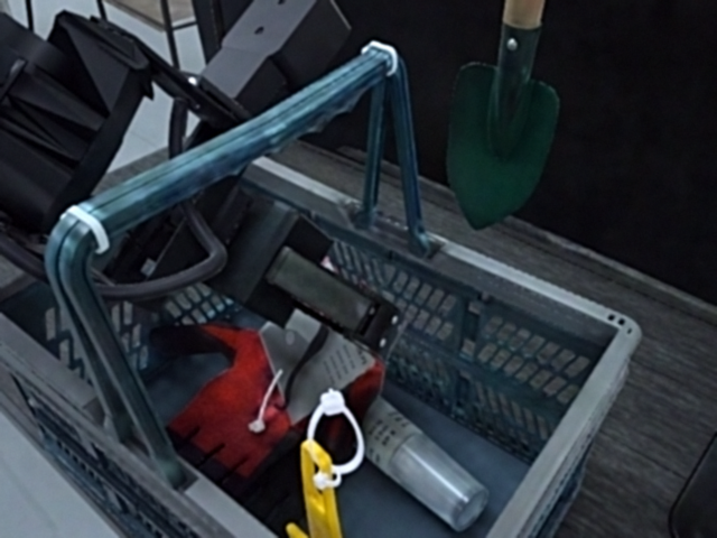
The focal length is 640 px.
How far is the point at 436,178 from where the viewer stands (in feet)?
2.112

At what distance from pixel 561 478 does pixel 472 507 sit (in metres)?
0.106

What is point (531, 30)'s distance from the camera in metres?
0.322

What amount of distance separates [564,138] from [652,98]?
0.080 meters

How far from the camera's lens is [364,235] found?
15.85 inches

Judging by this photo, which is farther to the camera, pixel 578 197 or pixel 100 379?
pixel 578 197

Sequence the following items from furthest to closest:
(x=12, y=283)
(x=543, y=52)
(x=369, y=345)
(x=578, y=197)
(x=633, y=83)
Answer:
(x=578, y=197)
(x=543, y=52)
(x=633, y=83)
(x=12, y=283)
(x=369, y=345)

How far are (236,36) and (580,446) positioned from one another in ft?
0.854

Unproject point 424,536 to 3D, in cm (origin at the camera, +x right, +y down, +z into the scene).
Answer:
(3.9, 16.0, 38.6)

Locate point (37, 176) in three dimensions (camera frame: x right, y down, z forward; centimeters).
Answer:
(-12.2, -3.5, 24.4)

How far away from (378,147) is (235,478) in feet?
0.731

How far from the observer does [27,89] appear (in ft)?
0.797

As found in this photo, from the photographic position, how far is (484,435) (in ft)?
1.436

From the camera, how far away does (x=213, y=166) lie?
0.241 meters

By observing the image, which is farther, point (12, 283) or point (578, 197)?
point (578, 197)

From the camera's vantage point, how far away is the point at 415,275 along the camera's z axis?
1.289 ft

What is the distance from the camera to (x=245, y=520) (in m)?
0.248

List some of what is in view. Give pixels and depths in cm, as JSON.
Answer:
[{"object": "green garden trowel", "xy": [517, 141], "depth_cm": 36.6}]
